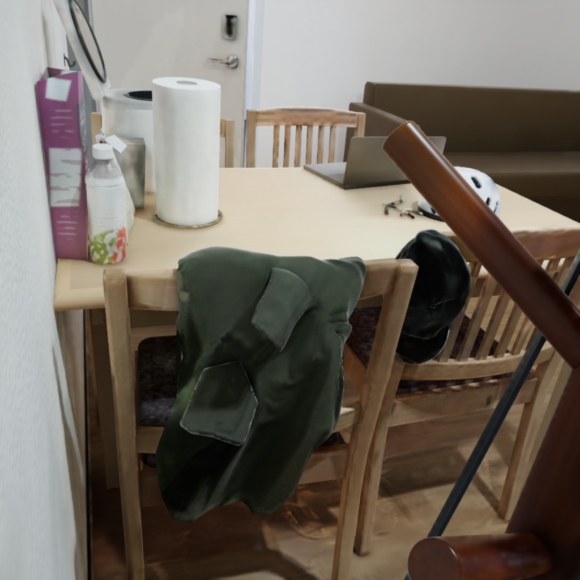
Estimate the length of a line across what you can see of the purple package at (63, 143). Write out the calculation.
Actual span: about 37.4 cm
Edges: (59, 69), (71, 259)
Span in pixels = sqrt((71 - 59)^2 + (259 - 69)^2) = 190 px
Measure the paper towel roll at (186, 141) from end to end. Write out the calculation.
Actual span: about 31.7 cm
Edges: (186, 77), (186, 225)
Span in pixels = 225 - 77 = 148 px
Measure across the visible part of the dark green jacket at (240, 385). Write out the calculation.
Actual span: about 24.2 cm
Edges: (175, 378), (342, 397)
Span in pixels = sqrt((342 - 175)^2 + (397 - 378)^2) = 168 px
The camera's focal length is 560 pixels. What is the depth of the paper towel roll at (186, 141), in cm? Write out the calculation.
Depth = focal length * actual span / span in pixels = 560 * 31.7 / 148 = 119.9 cm
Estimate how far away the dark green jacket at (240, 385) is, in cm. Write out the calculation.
Depth = focal length * actual span / span in pixels = 560 * 24.2 / 168 = 80.7 cm
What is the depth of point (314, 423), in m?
0.80
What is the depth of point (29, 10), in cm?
93.8
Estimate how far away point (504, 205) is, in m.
1.56
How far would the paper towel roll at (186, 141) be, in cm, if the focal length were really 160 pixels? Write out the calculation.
Depth = focal length * actual span / span in pixels = 160 * 31.7 / 148 = 34.3 cm
